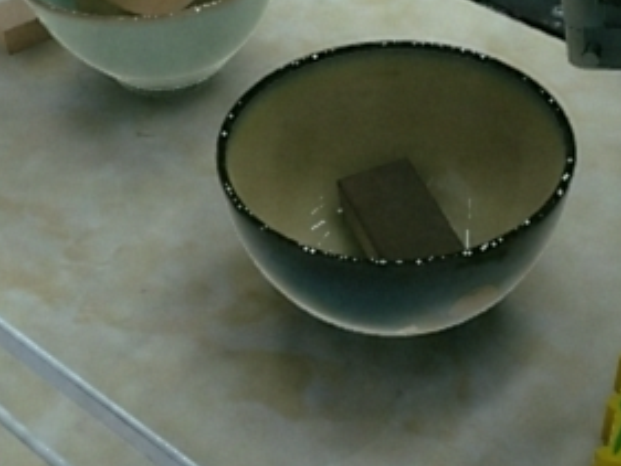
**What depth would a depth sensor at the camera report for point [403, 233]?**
Roughly 416 mm from the viewpoint.

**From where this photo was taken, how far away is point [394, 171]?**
The camera is 439 mm from point [394, 171].

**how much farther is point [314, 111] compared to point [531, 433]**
It's 62 mm deeper.

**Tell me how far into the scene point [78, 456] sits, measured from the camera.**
Looks like 389 mm.

